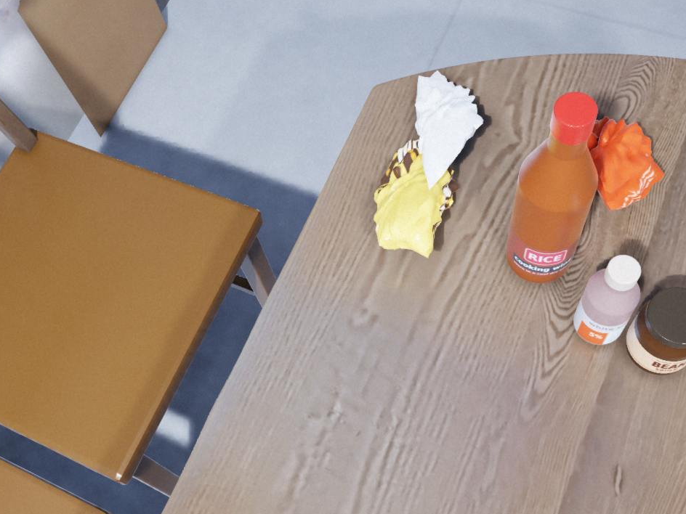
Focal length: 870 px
the crumpled white packet at (440,141) distance from viewpoint (metres) = 0.9
Euclidean distance the chair at (43,332) to the spot at (164,249) (metres) = 0.2
the light brown panel at (85,26) observed depth (metres) = 1.7
